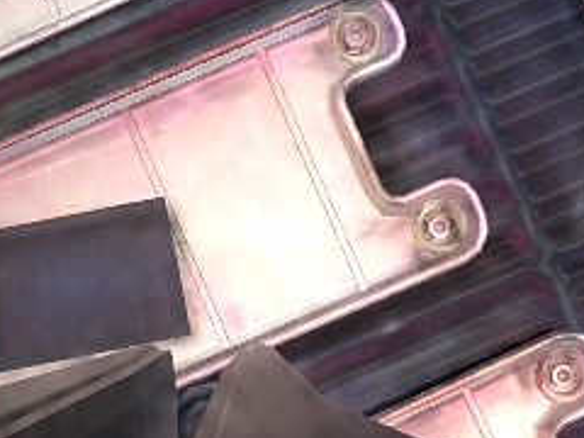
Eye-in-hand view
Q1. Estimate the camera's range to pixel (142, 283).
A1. 16.8 cm

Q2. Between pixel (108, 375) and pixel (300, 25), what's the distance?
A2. 10.2 cm

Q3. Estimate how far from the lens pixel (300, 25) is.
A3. 16.9 cm

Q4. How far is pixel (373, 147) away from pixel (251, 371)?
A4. 10.0 cm

